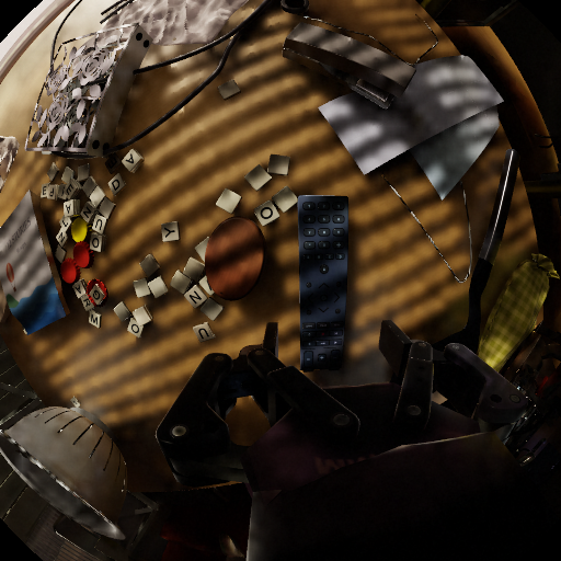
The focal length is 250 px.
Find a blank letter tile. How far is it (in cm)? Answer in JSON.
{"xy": [274, 165], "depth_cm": 21.3}
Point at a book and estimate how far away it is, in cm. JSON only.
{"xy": [22, 247], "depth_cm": 20.9}
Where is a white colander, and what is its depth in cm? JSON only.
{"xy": [92, 483], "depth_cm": 18.5}
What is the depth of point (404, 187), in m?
0.220
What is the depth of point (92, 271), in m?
0.243
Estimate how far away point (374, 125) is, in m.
0.198
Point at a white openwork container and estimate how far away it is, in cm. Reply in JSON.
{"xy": [138, 48], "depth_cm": 15.8}
